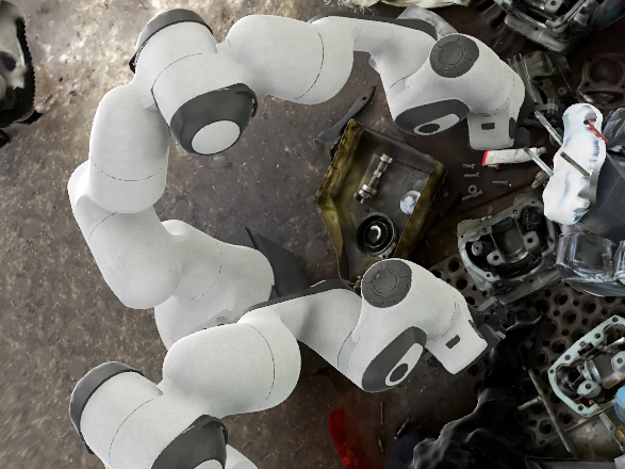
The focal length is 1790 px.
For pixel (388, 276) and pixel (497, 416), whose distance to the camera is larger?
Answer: pixel (497, 416)
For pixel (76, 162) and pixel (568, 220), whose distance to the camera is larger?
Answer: pixel (76, 162)
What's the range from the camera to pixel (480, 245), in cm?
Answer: 278
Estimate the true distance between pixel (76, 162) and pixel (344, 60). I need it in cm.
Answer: 102
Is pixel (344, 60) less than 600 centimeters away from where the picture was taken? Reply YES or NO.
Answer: YES.
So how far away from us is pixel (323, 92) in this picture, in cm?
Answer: 245
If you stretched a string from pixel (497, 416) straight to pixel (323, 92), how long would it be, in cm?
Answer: 61
